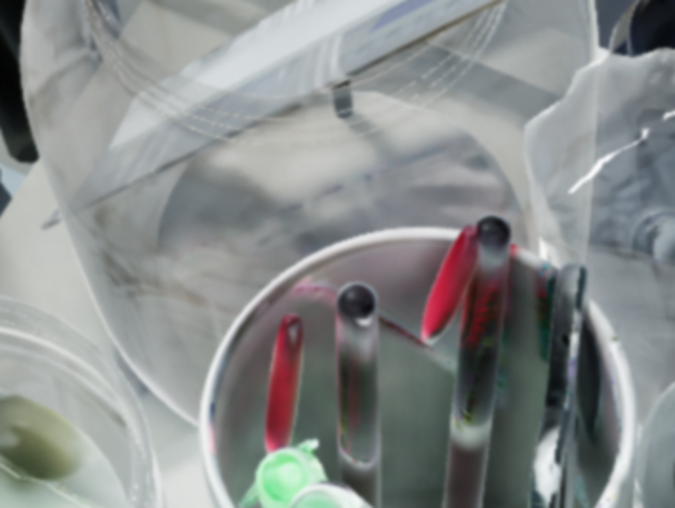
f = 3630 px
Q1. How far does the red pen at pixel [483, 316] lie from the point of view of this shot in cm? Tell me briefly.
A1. 67.0 cm, roughly.

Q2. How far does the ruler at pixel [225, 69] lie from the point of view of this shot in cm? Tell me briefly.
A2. 73.0 cm, roughly.

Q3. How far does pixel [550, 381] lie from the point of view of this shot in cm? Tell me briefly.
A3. 65.9 cm, roughly.

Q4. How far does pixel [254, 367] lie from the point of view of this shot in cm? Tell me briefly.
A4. 67.6 cm, roughly.

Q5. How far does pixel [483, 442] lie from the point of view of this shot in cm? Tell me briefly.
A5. 71.0 cm, roughly.

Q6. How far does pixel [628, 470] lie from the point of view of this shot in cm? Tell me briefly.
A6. 64.3 cm, roughly.

